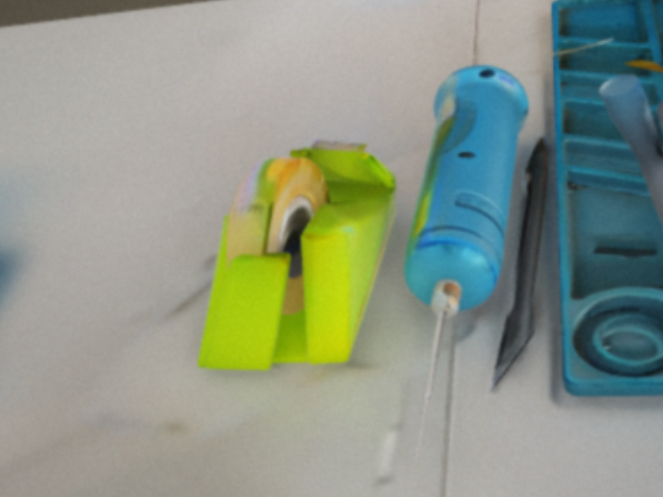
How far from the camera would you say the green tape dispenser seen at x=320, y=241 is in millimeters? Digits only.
349

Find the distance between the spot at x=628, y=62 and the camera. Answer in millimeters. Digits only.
495

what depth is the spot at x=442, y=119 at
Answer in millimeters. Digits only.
434

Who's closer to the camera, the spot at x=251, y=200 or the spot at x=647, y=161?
spot at x=647, y=161

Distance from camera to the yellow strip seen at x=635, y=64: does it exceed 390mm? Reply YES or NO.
YES

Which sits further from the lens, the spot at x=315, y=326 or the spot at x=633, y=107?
spot at x=315, y=326

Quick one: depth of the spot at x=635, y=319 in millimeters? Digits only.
356

